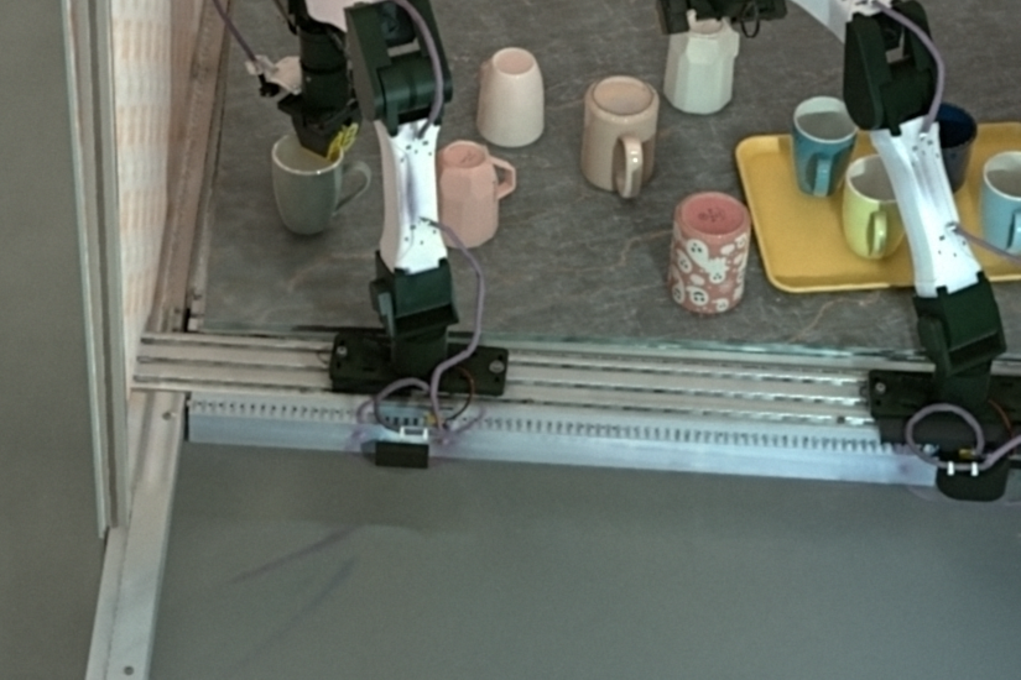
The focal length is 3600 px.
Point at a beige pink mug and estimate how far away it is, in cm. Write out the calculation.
Location: (621, 109)
Opposite edges: (615, 190), (623, 75)
Size in pixels = √((623 − 615)² + (190 − 75)²) = 115 px
Actual size ≈ 13.8 cm
Distance = focal length × actual size ÷ size in pixels = 3600 × 13.8 ÷ 115 = 432.0 cm
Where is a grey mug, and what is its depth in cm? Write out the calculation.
Location: (301, 208)
Opposite edges: (276, 143), (340, 210)
Size in pixels = √((340 − 276)² + (210 − 143)²) = 93 px
Actual size ≈ 11.3 cm
Distance = focal length × actual size ÷ size in pixels = 3600 × 11.3 ÷ 93 = 437.4 cm
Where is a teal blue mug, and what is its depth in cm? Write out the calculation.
Location: (829, 158)
Opposite edges: (790, 146), (856, 146)
Size in pixels = 856 − 790 = 66 px
Actual size ≈ 7.7 cm
Distance = focal length × actual size ÷ size in pixels = 3600 × 7.7 ÷ 66 = 420.0 cm
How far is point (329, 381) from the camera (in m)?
4.07
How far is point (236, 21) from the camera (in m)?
4.54
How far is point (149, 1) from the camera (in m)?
3.97
